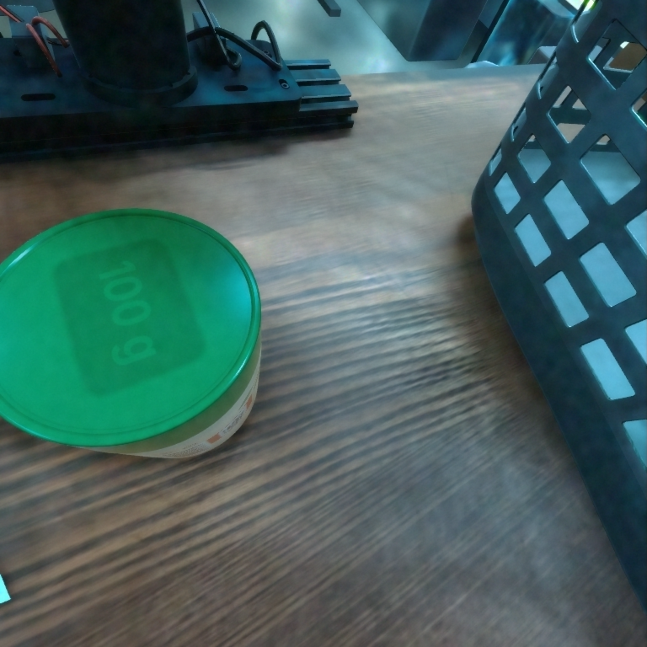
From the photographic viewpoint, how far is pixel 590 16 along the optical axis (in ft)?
0.529

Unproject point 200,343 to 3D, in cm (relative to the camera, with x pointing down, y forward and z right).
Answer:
(0.5, 8.2, -3.2)

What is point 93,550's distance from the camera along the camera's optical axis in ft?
0.414

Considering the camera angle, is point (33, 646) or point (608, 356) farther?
point (608, 356)

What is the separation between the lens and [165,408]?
74 millimetres

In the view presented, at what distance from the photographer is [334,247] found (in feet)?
0.698

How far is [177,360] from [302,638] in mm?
129

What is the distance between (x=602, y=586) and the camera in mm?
158

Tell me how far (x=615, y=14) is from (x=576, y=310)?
0.458ft

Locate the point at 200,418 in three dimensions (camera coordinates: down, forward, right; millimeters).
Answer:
(23, 79, -30)

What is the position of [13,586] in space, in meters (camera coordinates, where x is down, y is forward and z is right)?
(0.096, 0.118, -0.113)

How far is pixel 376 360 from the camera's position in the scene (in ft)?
0.606

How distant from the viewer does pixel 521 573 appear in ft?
0.503

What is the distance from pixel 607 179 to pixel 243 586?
0.375 meters

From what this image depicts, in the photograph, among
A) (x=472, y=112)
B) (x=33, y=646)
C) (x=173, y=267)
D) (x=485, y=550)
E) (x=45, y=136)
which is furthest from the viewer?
(x=472, y=112)

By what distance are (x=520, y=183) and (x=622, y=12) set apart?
67 mm

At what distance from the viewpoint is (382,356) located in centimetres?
18.6

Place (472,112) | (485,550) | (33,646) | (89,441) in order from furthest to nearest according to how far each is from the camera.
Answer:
(472,112), (485,550), (33,646), (89,441)

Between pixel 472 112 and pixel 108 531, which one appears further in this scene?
pixel 472 112

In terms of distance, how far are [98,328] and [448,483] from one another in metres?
0.167

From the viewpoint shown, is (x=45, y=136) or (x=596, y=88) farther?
(x=45, y=136)

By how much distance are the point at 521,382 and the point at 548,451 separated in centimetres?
4.0

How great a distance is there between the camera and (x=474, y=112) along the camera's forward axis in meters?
0.317
